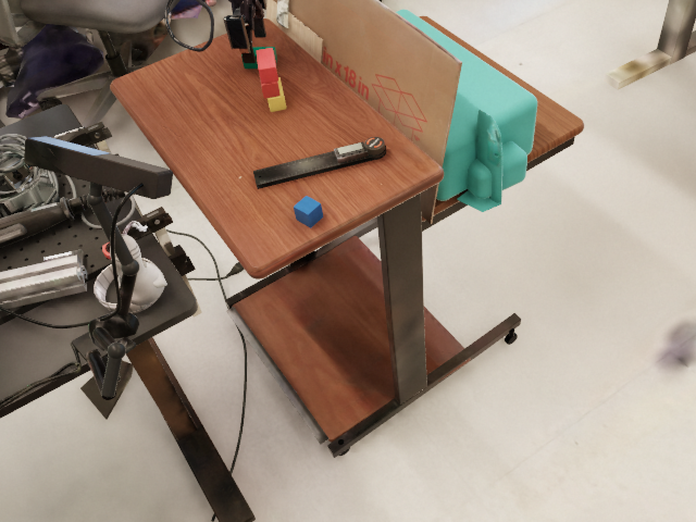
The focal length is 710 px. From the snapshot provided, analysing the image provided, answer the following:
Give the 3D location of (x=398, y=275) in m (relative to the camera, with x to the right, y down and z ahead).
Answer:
(0.092, 0.027, 1.291)

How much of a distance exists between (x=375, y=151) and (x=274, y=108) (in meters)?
0.228

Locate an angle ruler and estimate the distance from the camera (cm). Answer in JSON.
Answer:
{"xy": [376, 148], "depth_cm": 113.0}

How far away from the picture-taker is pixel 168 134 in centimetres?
124.7

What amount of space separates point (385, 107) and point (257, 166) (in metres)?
0.252

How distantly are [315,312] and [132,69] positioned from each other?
46.52 inches

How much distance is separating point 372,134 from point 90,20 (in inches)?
44.72

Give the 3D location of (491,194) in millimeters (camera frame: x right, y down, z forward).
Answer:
(250, -117, 1239)

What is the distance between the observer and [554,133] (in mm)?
1352

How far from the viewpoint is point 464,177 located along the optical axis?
1.235 m

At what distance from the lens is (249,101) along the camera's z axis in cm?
128.4

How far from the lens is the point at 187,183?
1.159 m

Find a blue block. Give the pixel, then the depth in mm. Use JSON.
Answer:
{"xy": [308, 206], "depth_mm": 1052}

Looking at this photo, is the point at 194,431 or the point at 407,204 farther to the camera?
the point at 194,431

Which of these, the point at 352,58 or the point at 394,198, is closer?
the point at 394,198

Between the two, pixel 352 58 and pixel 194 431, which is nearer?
pixel 352 58

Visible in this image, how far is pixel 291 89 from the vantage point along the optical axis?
1295 mm

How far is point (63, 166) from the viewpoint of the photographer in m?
0.814

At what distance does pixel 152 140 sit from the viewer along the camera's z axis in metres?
1.244
